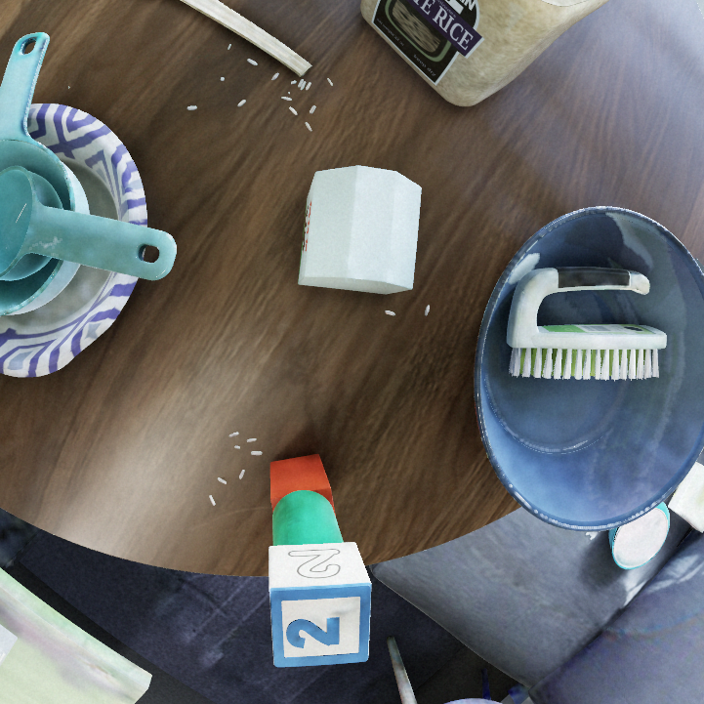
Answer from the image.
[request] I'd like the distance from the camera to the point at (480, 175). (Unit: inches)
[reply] 11.6
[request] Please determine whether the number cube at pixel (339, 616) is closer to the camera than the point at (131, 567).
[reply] Yes
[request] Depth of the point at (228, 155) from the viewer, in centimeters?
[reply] 27.1
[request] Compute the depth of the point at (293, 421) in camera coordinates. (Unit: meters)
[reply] 0.287
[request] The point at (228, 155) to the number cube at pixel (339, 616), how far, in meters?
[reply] 0.242
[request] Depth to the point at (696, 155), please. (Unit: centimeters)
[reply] 32.3
